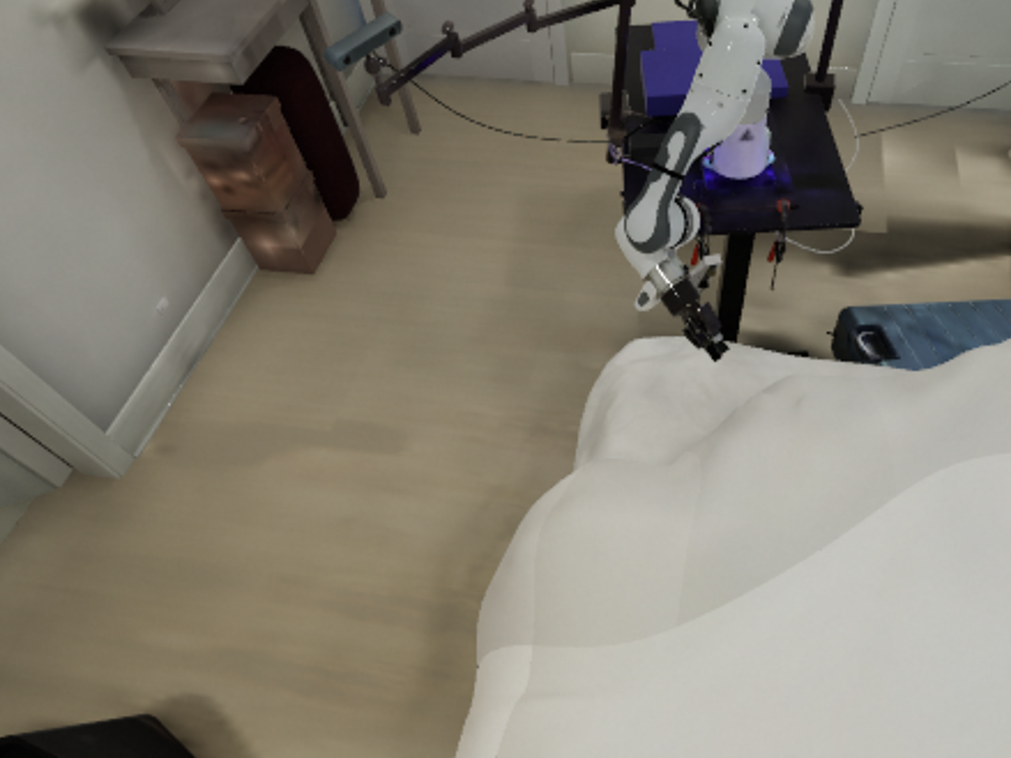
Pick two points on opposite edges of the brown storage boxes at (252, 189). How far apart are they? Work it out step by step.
Real span ≈ 34.4 cm
Endpoints: (223, 207), (302, 159)
Apparent span = √((302 - 223)² + (207 - 159)²) = 92 px
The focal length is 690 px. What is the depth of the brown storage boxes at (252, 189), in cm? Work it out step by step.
Distance from the camera = focal length · real span / apparent span = 690 · 34.4 / 92 = 258.0 cm
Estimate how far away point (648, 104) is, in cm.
198.9
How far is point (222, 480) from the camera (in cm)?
230.9
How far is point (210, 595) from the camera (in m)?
2.09
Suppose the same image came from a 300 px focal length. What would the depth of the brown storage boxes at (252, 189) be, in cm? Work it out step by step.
Distance from the camera = focal length · real span / apparent span = 300 · 34.4 / 92 = 112.2 cm
